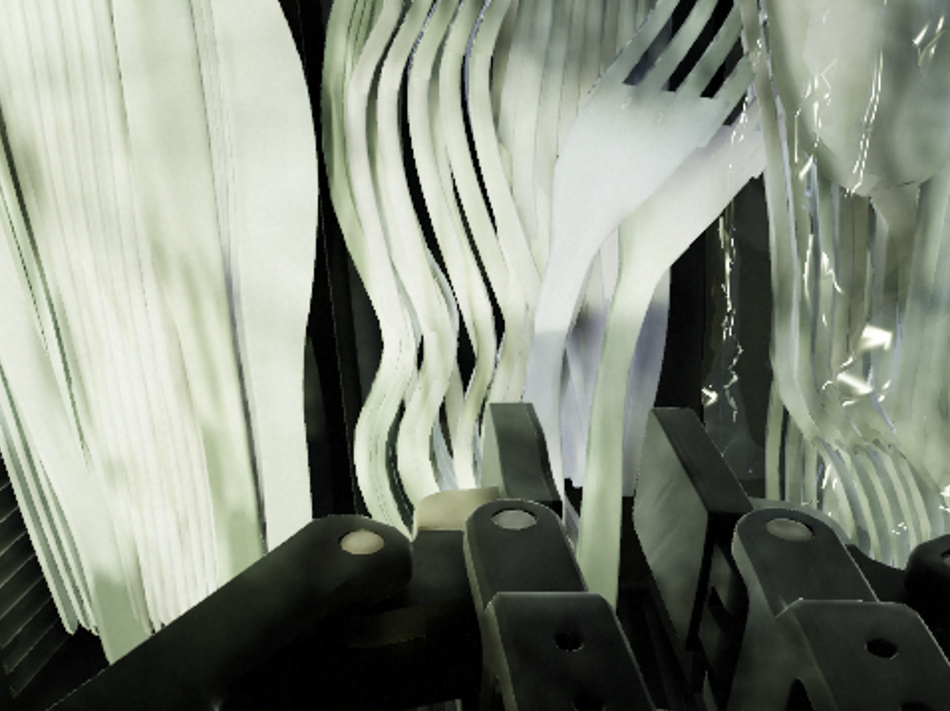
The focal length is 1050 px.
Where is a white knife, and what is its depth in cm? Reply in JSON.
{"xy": [263, 169], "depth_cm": 20.3}
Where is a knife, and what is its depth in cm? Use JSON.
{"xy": [173, 241], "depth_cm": 21.2}
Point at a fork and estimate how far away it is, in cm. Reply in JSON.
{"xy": [654, 136], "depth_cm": 19.7}
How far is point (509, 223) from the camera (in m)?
0.213
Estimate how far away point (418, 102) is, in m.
0.200
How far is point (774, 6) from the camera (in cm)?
17.9
